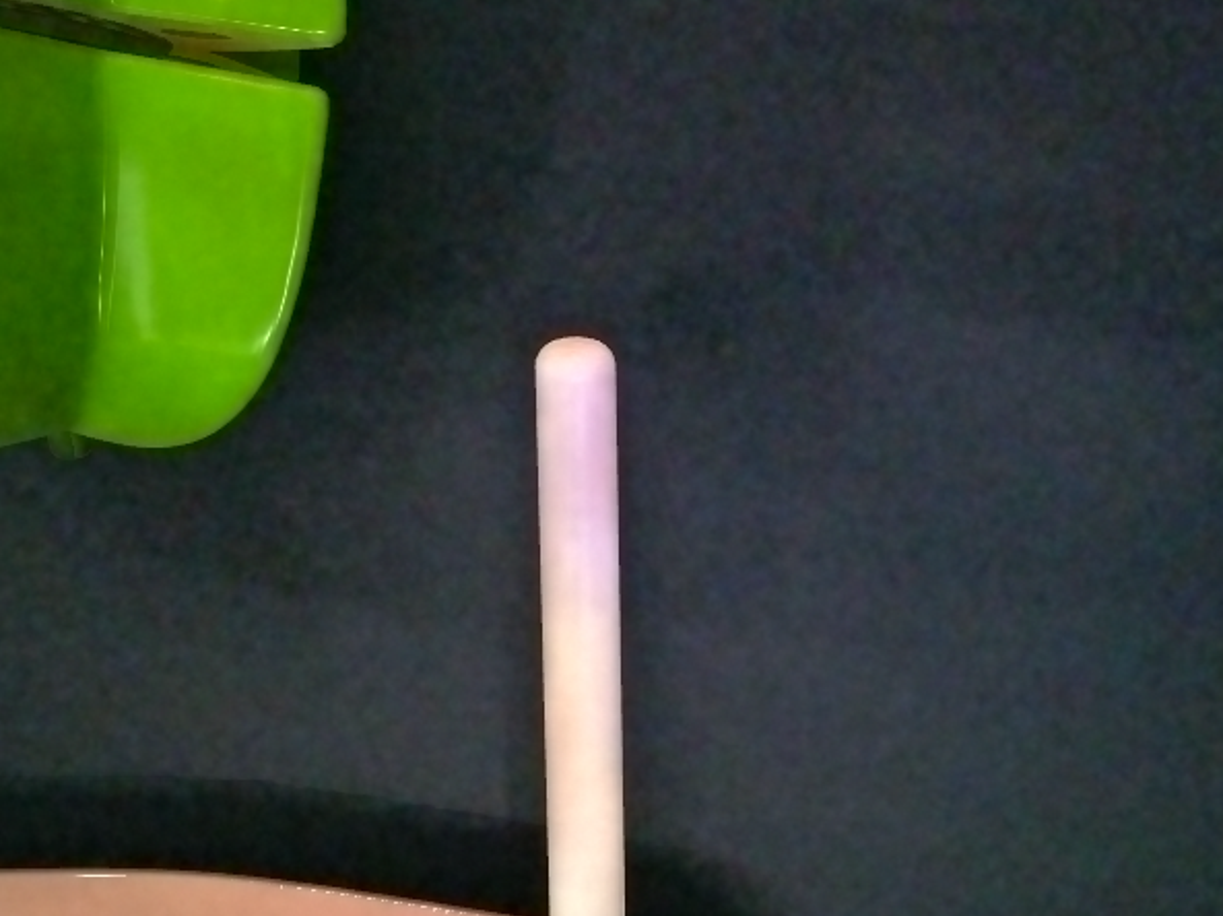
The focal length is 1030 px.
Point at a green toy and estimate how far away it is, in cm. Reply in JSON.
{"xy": [168, 211], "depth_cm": 7.4}
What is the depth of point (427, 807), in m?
0.13
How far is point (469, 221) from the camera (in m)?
0.11
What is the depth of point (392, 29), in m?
0.10
